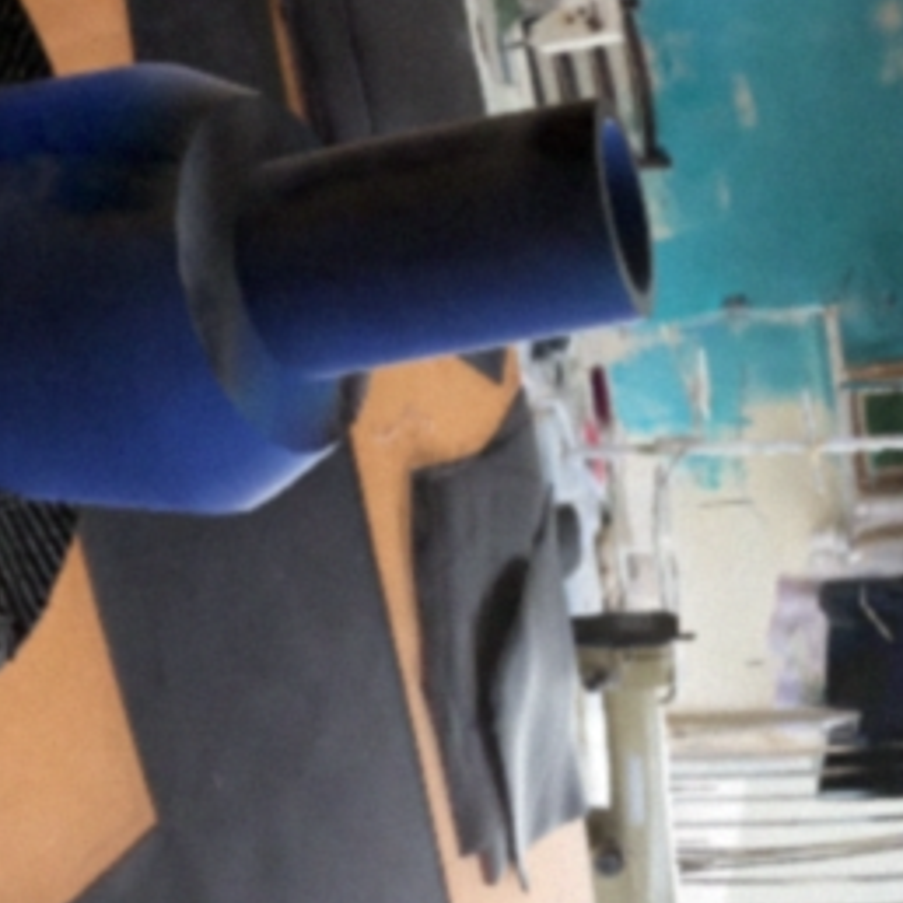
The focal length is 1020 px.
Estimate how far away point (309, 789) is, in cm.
51.1
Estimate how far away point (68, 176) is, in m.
0.119
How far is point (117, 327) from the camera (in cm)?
11.8
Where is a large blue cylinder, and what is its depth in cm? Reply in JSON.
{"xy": [99, 257], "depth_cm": 11.7}
